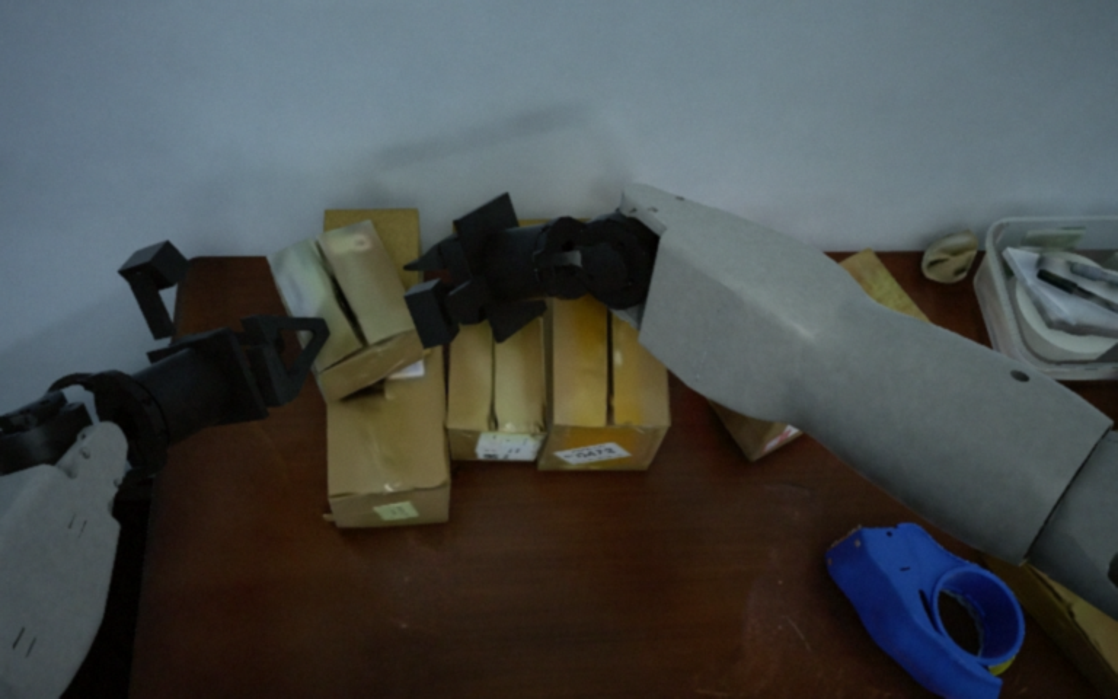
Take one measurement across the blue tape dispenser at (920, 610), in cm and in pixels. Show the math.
Real size ≈ 10.2 cm
Edge pixels: (891, 656), (955, 556)
Apparent size = √((955 - 891)² + (656 - 556)²) = 119 px
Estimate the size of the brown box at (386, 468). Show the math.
Real size ≈ 13.4 cm
Edge pixels: (386, 377), (386, 526)
Apparent size = 526 - 377 = 149 px
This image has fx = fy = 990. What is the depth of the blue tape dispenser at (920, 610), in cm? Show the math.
Distance = focal length · real size / apparent size = 990 · 10.2 / 119 = 84.9 cm
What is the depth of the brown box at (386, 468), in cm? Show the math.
Distance = focal length · real size / apparent size = 990 · 13.4 / 149 = 89.0 cm
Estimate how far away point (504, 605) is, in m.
0.855
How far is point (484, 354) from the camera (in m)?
0.843
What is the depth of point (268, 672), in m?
0.818
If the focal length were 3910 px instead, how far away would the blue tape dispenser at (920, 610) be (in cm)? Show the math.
Distance = focal length · real size / apparent size = 3910 · 10.2 / 119 = 335.1 cm
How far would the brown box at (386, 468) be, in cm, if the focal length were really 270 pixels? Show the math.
Distance = focal length · real size / apparent size = 270 · 13.4 / 149 = 24.3 cm
